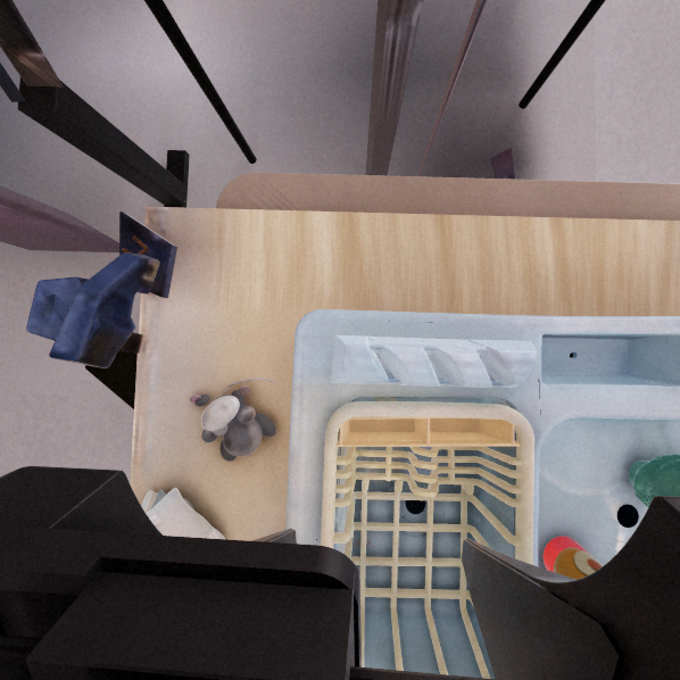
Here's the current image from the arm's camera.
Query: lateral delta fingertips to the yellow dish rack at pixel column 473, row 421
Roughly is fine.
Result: 7 centimeters right.
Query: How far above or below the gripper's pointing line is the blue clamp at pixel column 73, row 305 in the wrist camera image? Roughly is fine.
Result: 9 centimeters up.
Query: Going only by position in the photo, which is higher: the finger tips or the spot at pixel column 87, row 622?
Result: In the photo, the finger tips appear higher than the spot at pixel column 87, row 622.
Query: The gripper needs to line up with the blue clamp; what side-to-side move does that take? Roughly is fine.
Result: 21 centimeters left.
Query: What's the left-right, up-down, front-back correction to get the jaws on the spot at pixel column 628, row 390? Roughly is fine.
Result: 16 centimeters right, 3 centimeters up and 9 centimeters forward.
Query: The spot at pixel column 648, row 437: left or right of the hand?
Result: Right.
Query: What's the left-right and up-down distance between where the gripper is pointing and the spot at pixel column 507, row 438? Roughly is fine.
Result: 8 centimeters right and 1 centimeter up.
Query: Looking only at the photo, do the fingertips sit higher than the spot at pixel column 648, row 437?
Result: No.
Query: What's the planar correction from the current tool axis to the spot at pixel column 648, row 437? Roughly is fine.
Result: The gripper should go 22 centimeters right and 3 centimeters down.
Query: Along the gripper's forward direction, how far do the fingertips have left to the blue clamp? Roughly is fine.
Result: 9 centimeters.
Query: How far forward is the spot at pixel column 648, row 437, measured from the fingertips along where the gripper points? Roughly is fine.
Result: 13 centimeters.
